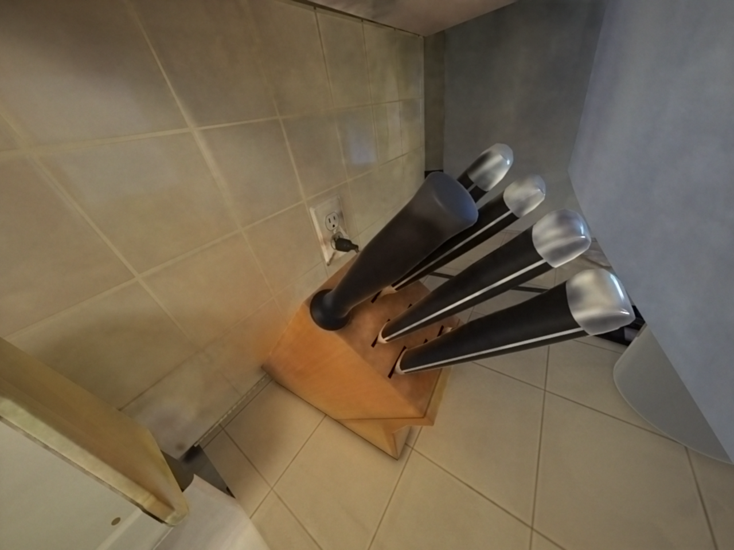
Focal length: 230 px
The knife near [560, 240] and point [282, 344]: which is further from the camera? Point [282, 344]
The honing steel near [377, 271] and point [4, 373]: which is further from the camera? Point [4, 373]
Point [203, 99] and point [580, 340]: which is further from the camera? Point [580, 340]
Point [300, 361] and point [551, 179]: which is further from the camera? Point [551, 179]
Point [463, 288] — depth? About 11.1 cm
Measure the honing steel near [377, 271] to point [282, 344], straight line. About 17.8 cm
